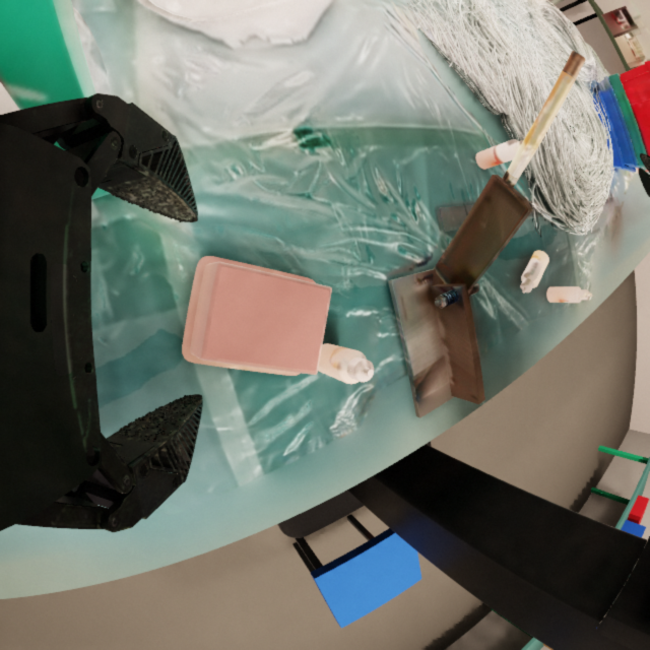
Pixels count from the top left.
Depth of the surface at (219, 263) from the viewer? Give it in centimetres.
26.0 cm.
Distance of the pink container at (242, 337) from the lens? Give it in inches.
10.6 in.
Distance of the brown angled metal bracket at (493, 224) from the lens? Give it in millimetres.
341 mm.
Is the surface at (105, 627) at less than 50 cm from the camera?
No.
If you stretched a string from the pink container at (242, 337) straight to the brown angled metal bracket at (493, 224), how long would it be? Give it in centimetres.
30.1 cm.
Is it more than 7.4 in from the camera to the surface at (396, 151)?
Yes.
